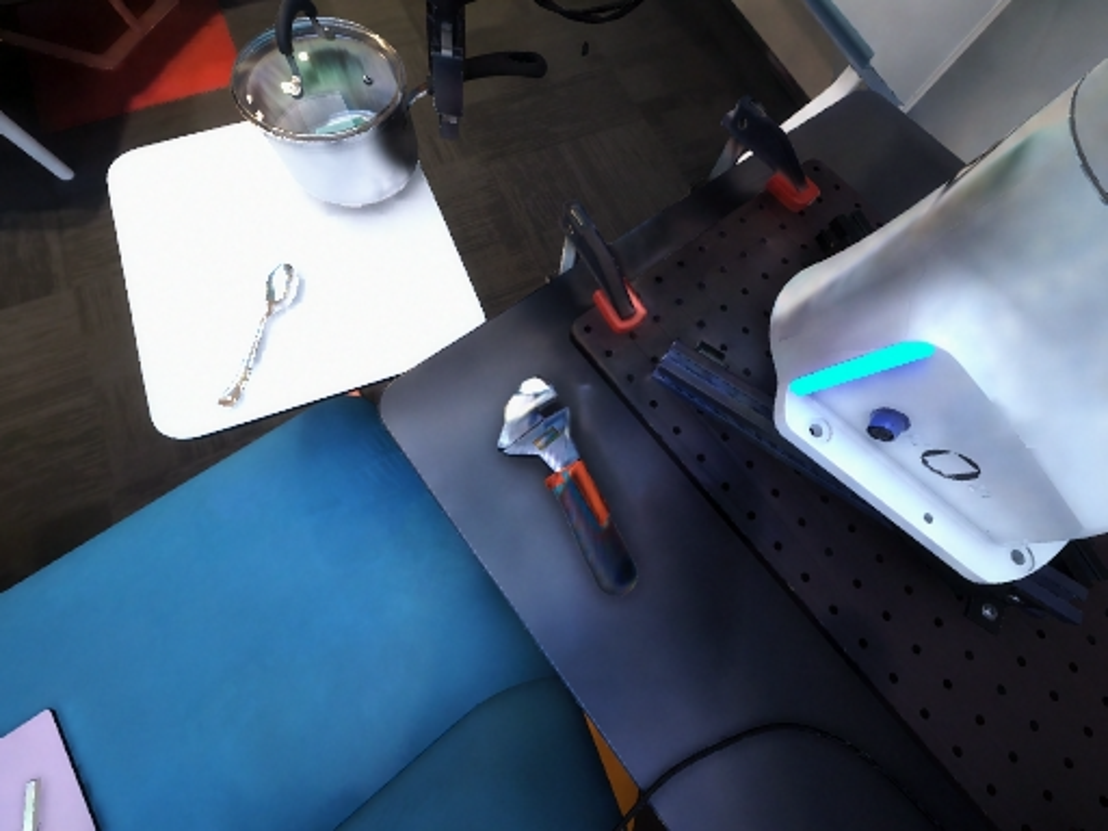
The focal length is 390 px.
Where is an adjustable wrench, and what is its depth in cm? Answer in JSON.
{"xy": [550, 446], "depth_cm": 27.2}
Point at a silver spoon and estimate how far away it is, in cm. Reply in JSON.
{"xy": [278, 293], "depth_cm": 45.0}
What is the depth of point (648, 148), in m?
1.371
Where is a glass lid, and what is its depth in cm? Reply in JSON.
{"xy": [351, 91], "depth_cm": 39.7}
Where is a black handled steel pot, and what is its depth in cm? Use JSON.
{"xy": [379, 165], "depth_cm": 44.6}
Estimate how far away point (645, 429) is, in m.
0.297
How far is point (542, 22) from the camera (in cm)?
150.4
